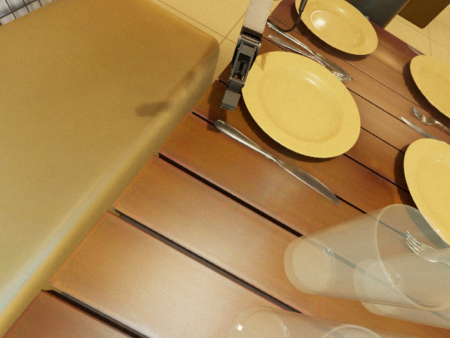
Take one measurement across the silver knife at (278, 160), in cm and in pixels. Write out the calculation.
Real size ≈ 21.8 cm
Edges: (216, 121), (337, 197)
Size in pixels = sqrt((337 - 216)^2 + (197 - 121)^2) = 143 px
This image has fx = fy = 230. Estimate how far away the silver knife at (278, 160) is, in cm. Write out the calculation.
Distance = focal length * real size / size in pixels = 230 * 21.8 / 143 = 35.1 cm
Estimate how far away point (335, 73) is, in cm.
49.4
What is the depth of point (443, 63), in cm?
62.3
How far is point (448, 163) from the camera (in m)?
0.46
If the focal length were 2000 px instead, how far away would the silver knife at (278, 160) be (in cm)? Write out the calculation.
Distance = focal length * real size / size in pixels = 2000 * 21.8 / 143 = 304.9 cm
